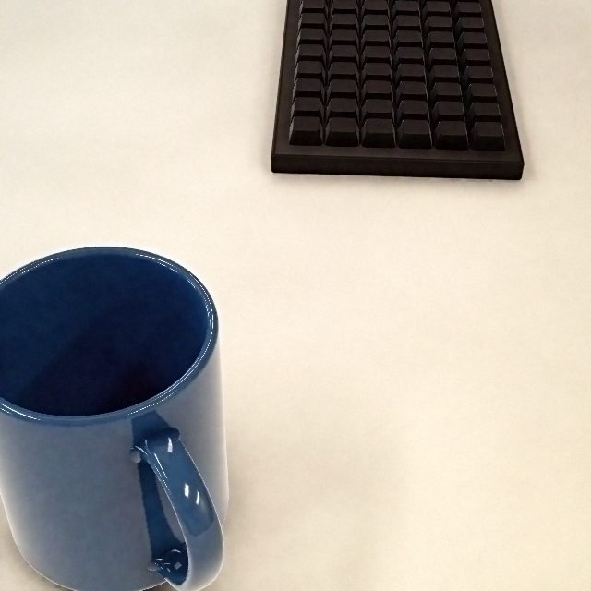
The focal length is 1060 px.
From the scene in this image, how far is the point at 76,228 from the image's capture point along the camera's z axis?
51.7 centimetres

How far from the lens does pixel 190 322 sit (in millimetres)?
361

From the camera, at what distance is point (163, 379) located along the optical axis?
395 millimetres

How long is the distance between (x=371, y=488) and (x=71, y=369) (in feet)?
0.397

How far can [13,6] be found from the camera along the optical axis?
0.686m

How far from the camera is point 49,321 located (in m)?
0.370

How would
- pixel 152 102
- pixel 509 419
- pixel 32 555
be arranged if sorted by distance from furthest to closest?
1. pixel 152 102
2. pixel 509 419
3. pixel 32 555

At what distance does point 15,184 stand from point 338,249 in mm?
172

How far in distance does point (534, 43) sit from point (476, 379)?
292 millimetres

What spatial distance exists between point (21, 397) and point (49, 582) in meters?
0.065

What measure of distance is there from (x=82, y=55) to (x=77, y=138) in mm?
88

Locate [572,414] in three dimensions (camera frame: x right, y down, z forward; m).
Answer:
(0.112, 0.048, 0.431)

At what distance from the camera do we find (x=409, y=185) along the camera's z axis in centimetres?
54.5

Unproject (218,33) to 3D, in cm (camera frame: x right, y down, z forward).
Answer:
(-4.8, -16.3, 66.0)

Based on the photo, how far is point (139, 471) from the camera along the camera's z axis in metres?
0.322

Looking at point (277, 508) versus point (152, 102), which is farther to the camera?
point (152, 102)

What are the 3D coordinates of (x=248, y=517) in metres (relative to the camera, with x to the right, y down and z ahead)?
(-0.017, 0.082, 0.392)

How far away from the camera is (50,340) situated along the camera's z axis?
14.76 inches

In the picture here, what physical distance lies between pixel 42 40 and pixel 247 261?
0.248 meters

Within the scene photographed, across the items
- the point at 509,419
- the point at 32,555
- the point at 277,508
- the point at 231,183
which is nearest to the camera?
the point at 32,555

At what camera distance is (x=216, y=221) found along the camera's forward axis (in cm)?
52.2

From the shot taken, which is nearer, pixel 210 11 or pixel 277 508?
pixel 277 508

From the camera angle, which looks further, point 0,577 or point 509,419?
point 509,419
